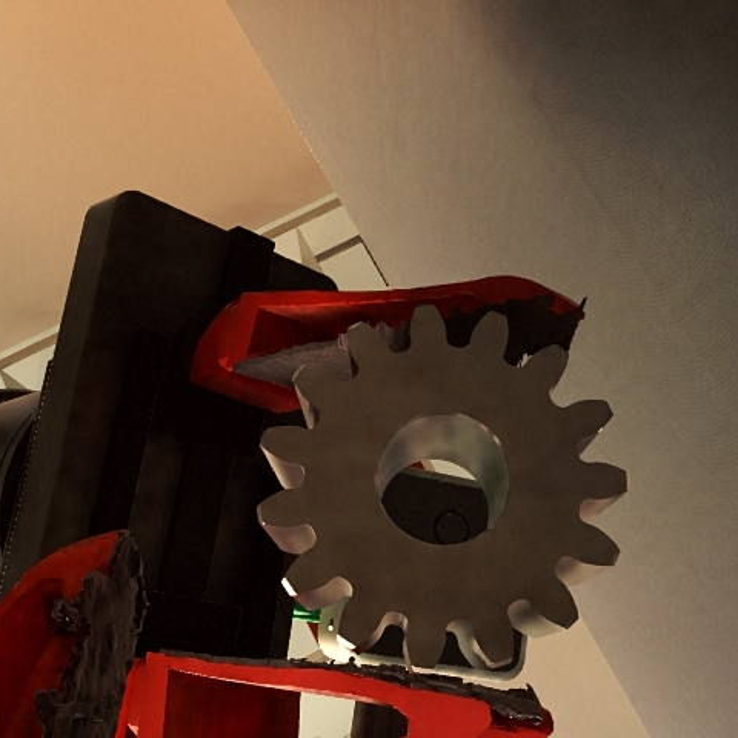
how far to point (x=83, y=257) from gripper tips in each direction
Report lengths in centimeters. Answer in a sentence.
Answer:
It needs 6.7 centimetres left, 0.4 centimetres up and 8.9 centimetres forward.
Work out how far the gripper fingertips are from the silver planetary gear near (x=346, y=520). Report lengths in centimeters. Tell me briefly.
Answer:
2.0 centimetres.
